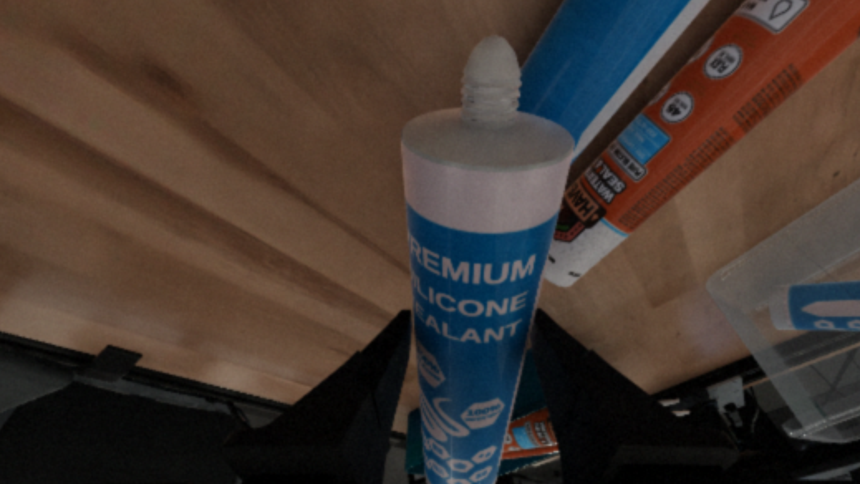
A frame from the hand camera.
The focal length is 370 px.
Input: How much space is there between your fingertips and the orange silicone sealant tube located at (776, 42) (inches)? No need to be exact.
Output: ~7 in
